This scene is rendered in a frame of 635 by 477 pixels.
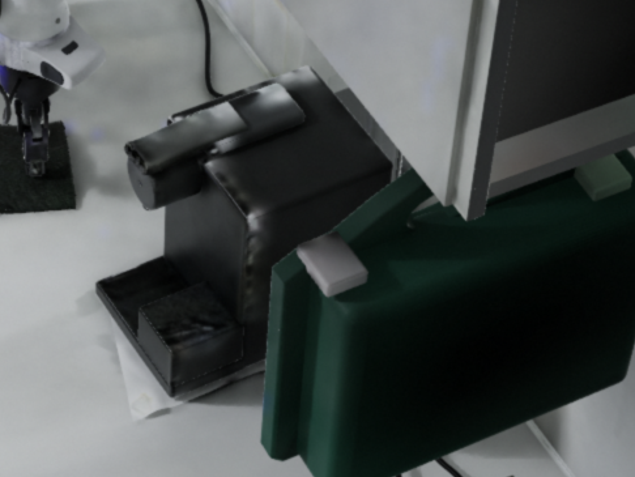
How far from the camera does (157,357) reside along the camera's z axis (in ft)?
9.380

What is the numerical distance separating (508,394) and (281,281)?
28.7cm

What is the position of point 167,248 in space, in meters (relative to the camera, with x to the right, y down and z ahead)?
(-0.168, 0.012, 2.964)

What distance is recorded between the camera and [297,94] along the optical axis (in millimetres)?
2865

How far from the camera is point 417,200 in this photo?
2.267 m

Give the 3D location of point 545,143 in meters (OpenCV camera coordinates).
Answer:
(0.190, -0.080, 2.207)

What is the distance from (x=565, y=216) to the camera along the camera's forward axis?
2324mm

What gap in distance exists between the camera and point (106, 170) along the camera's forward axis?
310.8 centimetres

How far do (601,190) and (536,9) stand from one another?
27.4cm

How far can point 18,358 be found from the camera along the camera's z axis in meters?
2.901

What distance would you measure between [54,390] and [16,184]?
303 mm

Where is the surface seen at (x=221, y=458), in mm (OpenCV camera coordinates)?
(-103, 234, 2823)

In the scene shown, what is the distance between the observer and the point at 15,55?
292.1 cm

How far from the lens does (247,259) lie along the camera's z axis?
2.776m

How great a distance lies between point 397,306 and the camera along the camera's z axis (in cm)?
224.3
